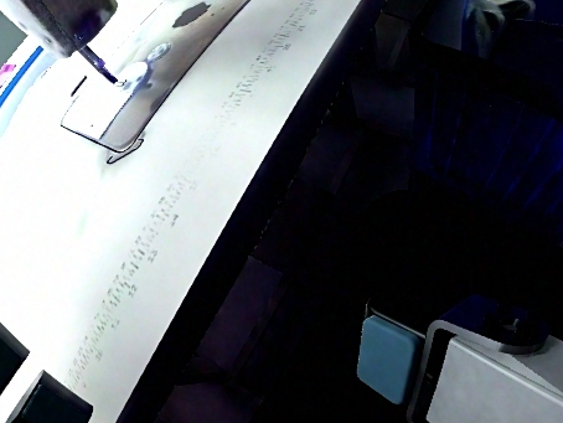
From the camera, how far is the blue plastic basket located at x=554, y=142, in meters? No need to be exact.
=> 0.31 m
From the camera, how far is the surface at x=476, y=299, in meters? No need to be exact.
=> 0.07 m
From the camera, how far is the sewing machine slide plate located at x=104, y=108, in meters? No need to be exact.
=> 0.27 m
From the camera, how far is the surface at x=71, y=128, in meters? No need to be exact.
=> 0.28 m
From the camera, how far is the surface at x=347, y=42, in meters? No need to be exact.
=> 0.22 m
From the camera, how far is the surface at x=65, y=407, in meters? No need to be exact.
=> 0.08 m
